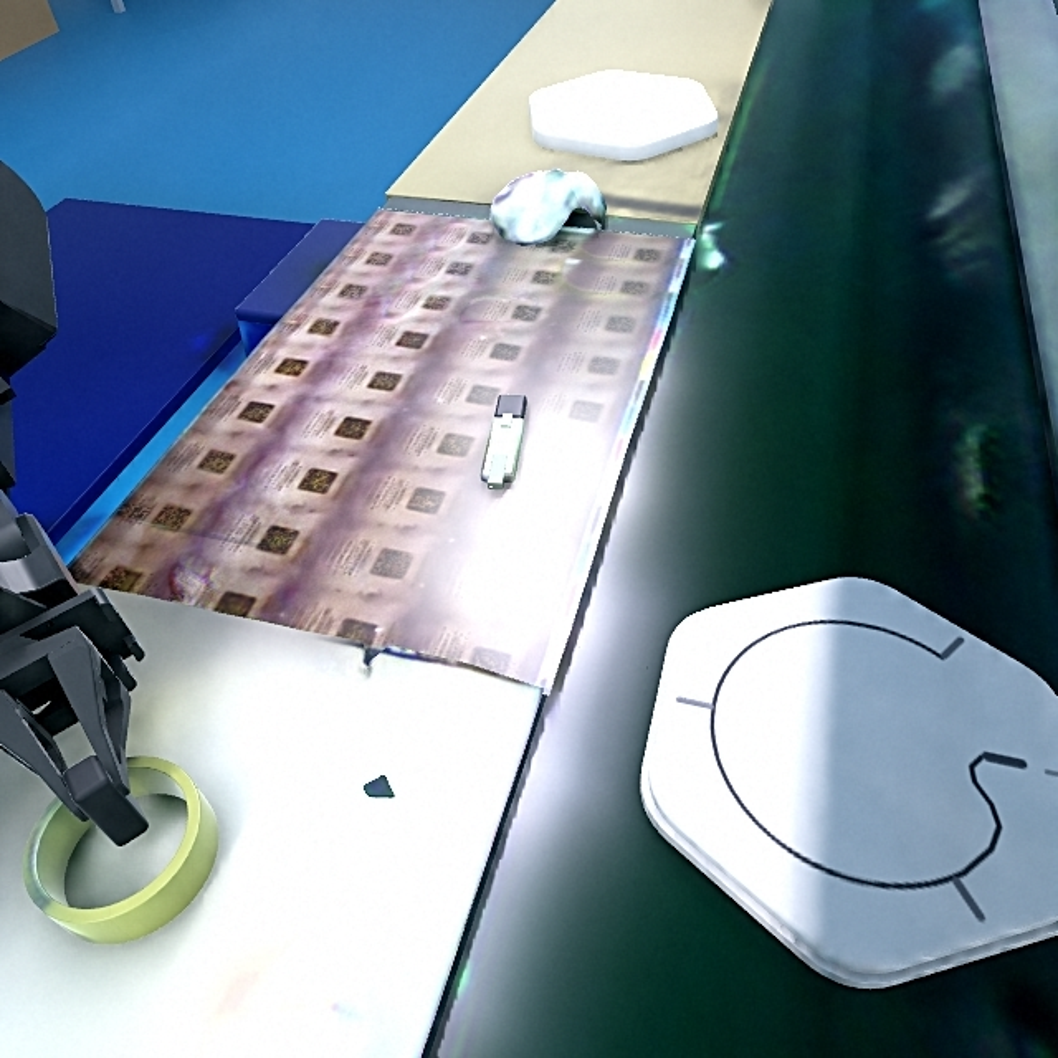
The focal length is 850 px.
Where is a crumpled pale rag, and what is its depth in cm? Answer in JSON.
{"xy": [539, 219], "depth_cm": 91.7}
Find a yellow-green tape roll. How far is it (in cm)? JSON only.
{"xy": [40, 867], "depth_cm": 43.9}
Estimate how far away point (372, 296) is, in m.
0.862
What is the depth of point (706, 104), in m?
1.111
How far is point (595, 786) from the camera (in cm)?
50.2
